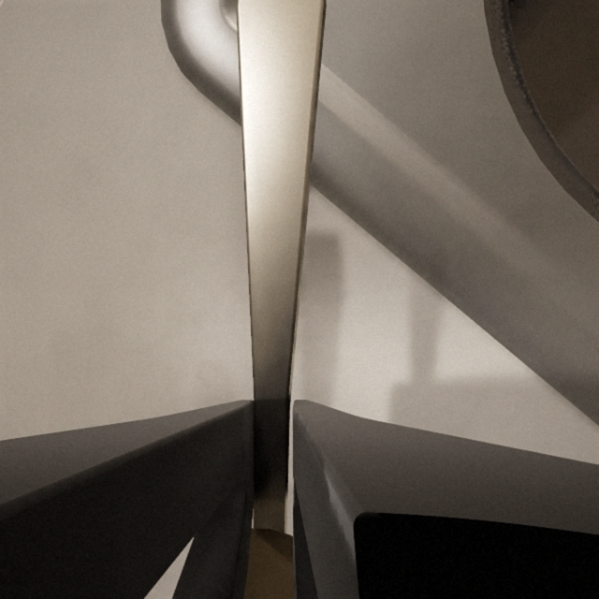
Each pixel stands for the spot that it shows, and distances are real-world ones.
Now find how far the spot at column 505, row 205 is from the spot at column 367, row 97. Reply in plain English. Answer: Best guess: 0.045 m.
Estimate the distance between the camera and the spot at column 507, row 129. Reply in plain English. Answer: Its depth is about 0.117 m.
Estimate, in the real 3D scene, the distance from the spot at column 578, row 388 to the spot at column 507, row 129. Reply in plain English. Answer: 0.070 m or so.
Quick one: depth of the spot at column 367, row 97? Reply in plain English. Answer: It's roughly 0.121 m from the lens.
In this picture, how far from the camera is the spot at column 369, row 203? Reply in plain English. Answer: 0.124 m or so.
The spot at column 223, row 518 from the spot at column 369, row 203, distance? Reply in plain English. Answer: I get 0.085 m.
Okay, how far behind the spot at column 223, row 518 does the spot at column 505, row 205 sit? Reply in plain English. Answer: 0.054 m behind.
